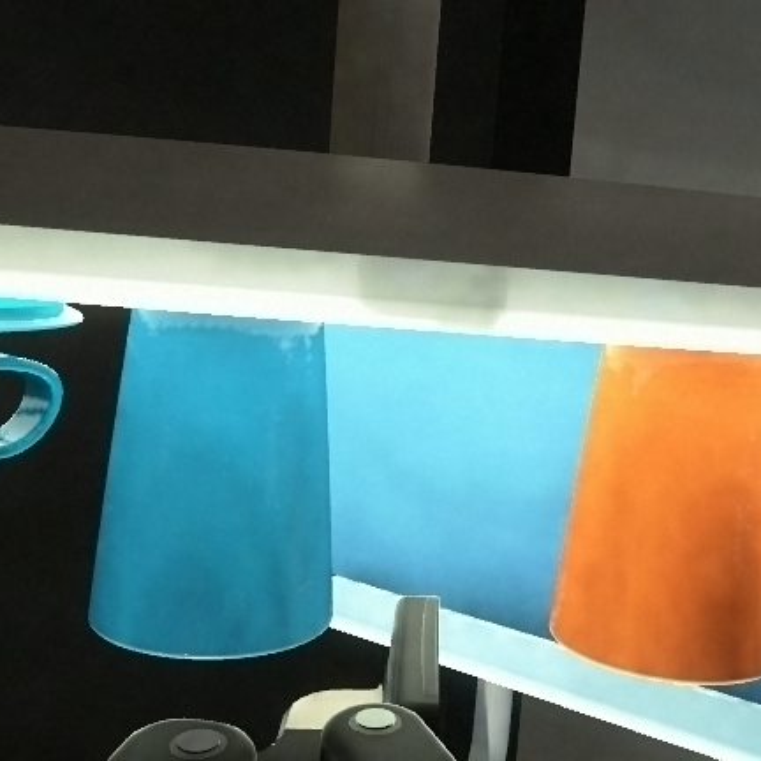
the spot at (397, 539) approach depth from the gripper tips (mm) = 131
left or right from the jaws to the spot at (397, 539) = left
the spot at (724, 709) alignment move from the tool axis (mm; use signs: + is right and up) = +33, -40
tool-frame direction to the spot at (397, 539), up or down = down
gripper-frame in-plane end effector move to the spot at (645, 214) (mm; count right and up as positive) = +5, +69
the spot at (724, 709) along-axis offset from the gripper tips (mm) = 55
